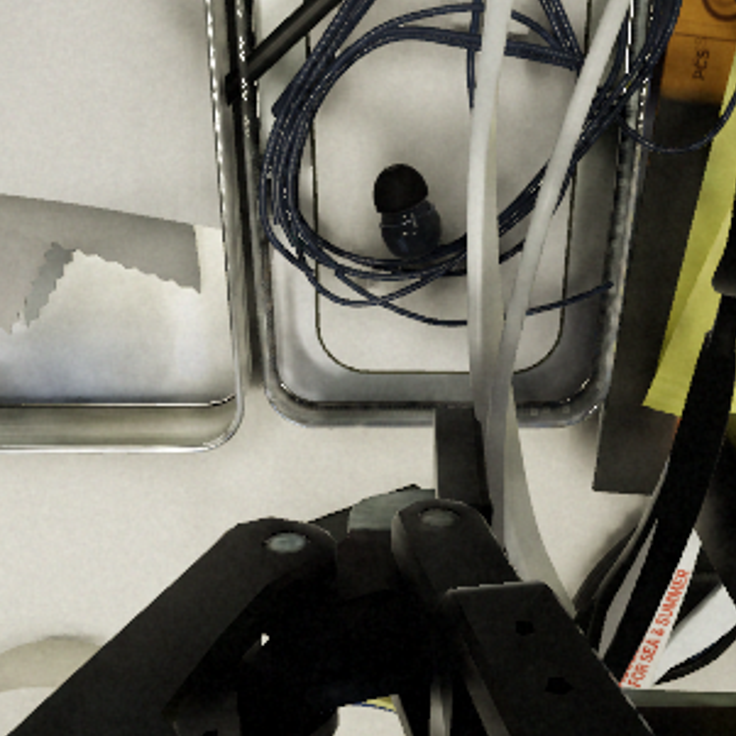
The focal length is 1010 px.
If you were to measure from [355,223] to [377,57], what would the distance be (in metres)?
0.036

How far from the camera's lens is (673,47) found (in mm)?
210

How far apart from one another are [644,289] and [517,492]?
0.272ft

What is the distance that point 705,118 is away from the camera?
215 mm

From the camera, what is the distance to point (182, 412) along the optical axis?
249mm

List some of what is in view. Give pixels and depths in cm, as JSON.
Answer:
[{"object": "earphones", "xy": [402, 211], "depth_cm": 22.1}]

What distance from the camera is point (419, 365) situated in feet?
0.812

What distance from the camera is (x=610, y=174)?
0.229 metres

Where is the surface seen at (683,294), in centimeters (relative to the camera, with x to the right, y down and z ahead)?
(7.2, -1.6, 22.9)

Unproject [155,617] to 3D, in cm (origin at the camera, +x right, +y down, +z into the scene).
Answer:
(-2.2, 2.6, 10.3)

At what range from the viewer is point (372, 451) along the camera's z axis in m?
0.260

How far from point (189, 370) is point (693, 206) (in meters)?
0.123

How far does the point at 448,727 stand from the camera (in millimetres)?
99

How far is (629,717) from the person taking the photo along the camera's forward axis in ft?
0.265
